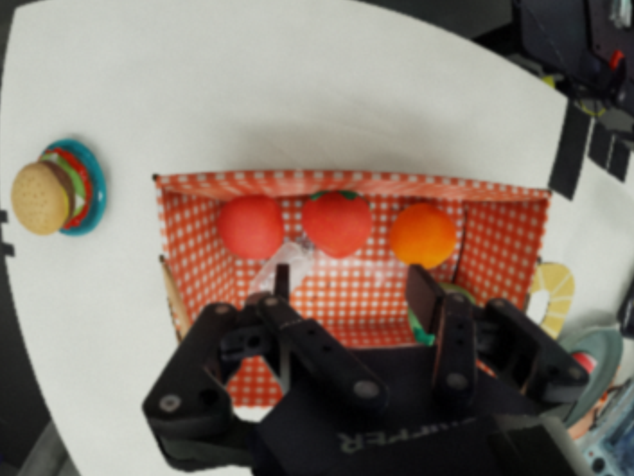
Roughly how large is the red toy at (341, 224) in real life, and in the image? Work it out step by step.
Physical size ≈ 5.1 cm
Opposite edges: (302, 224), (373, 224)
Size in the image = 373 − 302 = 71 px
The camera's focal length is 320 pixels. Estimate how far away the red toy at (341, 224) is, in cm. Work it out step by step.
Distance = focal length × physical size ÷ size in the image = 320 × 5.1 ÷ 71 = 23.0 cm
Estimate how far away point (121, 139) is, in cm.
25.4
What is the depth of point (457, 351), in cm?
8.4
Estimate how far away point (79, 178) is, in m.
0.240
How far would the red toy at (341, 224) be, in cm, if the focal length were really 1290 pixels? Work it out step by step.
Distance = focal length × physical size ÷ size in the image = 1290 × 5.1 ÷ 71 = 92.7 cm
